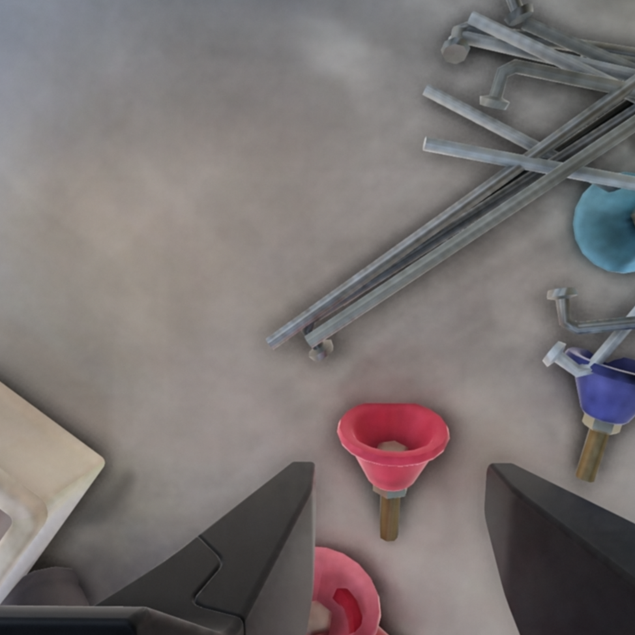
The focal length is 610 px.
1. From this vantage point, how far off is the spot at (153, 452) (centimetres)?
It's about 13.7 cm away.
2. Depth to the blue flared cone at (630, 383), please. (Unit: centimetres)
It's about 11.7 cm away.
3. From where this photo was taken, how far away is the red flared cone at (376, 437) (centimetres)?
Roughly 13.4 cm.
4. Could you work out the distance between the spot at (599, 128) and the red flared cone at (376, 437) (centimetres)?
Best guess: 7.7 cm.
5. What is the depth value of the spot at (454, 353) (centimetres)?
About 13.5 cm from the camera.
